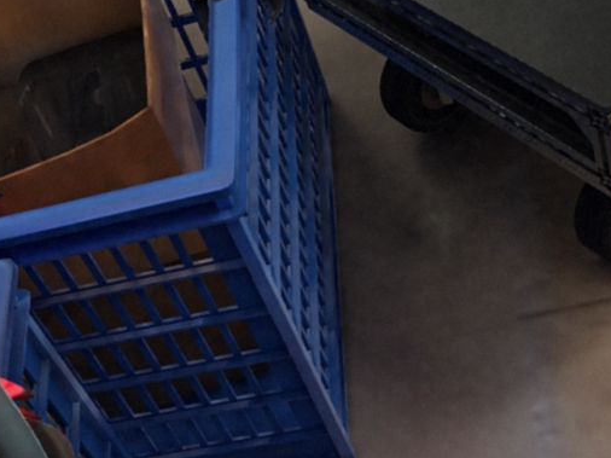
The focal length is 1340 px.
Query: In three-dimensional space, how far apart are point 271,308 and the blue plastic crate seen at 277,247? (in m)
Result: ~0.08 meters.
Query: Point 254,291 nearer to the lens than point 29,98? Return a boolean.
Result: True
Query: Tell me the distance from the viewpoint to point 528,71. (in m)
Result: ~1.34 meters.
